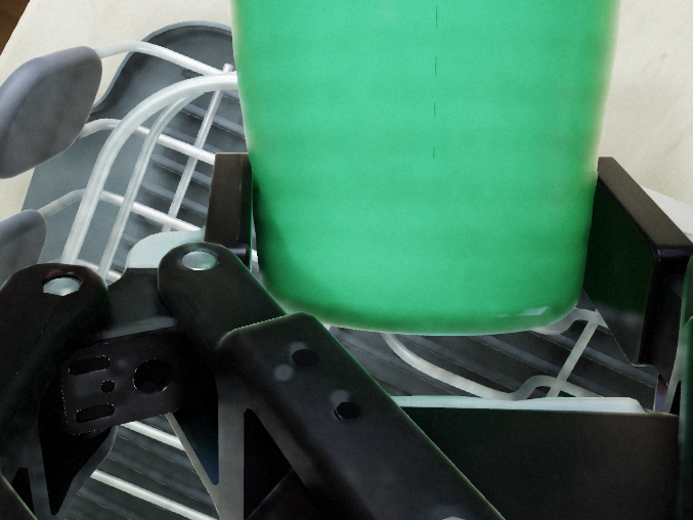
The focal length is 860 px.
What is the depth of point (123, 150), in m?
0.358
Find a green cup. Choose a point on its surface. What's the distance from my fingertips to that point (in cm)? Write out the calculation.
Where the fingertips would meet: pixel (406, 185), depth ≈ 17.0 cm
Green cup: pixel (361, 34), depth ≈ 12.8 cm
Ahead = object depth − fingertip depth = 12.8 − 17.0 = -4.2 cm
Right of the fingertips ≈ -1.4 cm
Down from the fingertips ≈ -2.4 cm
Distance = √(ahead² + right² + down²) = √((-4.2)² + (-1.4)² + (-2.4)²) = 5.0 cm
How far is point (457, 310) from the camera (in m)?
0.130
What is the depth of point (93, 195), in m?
0.256
